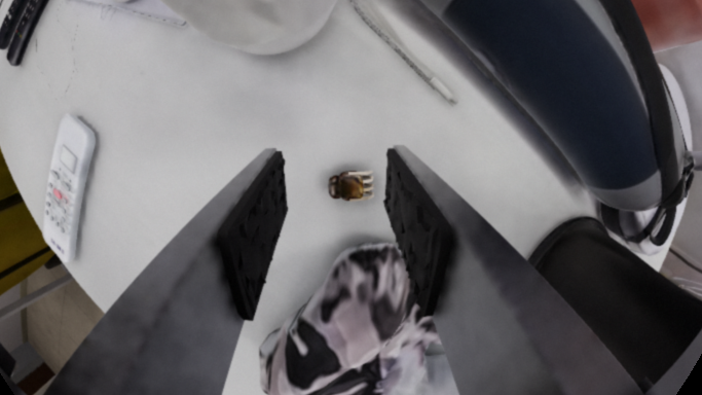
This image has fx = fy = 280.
gripper-frame vertical shift to the speaker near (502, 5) (mm): 72 up
sideways offset of the speaker from fingertips (mm): 76 right
claw tip to the brown hair clip distance (mm): 70
